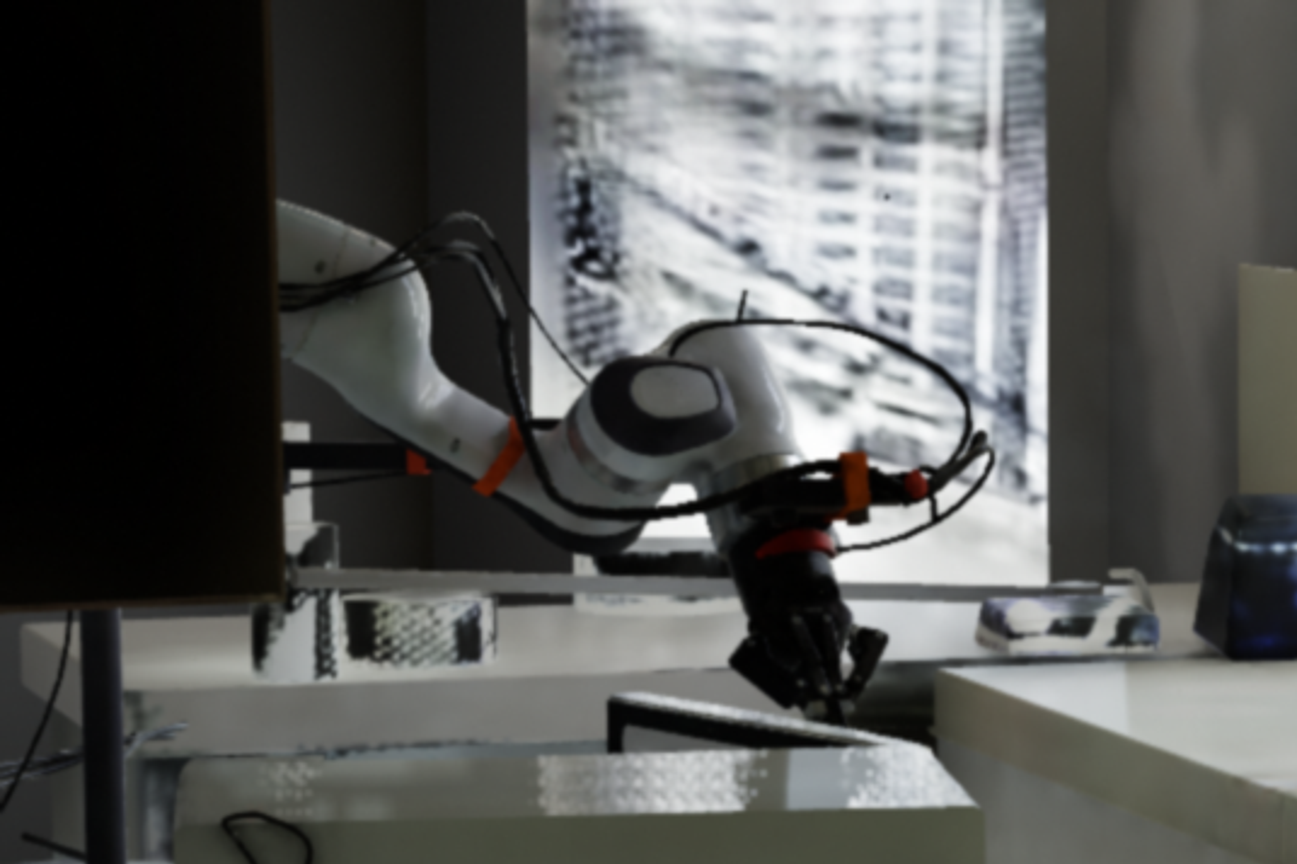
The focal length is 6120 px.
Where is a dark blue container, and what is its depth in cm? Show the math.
Location: (1240, 613)
Edges: (1261, 660), (1279, 494)
Apparent span = sqrt((1279 - 1261)^2 + (660 - 494)^2) = 167 px
True span ≈ 15.9 cm
Depth = focal length * true span / apparent span = 6120 * 15.9 / 167 = 582.7 cm
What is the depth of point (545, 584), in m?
5.754
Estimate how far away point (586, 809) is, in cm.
399.8
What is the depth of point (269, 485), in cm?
366.6
